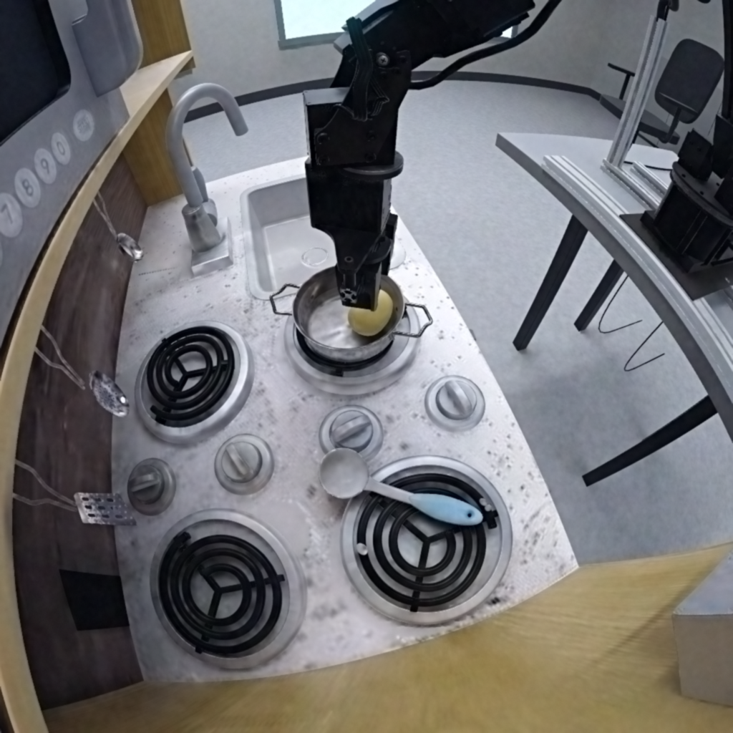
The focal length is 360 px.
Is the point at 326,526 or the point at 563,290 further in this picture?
the point at 563,290

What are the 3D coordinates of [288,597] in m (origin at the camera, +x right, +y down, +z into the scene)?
(-0.058, 0.172, 0.226)

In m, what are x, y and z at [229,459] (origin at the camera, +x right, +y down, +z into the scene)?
(-0.114, 0.078, 0.278)

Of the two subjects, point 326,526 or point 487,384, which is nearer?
point 326,526

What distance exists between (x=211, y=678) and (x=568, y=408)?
1048mm

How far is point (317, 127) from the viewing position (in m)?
0.146

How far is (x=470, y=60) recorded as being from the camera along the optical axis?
0.417 feet

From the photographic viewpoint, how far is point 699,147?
0.201 m

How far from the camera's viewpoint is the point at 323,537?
25.6 cm

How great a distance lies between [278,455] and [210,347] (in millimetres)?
137

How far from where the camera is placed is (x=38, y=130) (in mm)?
67

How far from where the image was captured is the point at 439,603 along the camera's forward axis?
21.2cm

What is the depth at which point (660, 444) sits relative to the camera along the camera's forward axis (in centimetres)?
54.2

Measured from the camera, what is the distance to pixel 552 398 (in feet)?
3.156

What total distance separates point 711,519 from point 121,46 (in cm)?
151.9

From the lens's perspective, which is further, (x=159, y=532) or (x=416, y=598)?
(x=159, y=532)

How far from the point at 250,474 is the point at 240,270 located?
0.251m
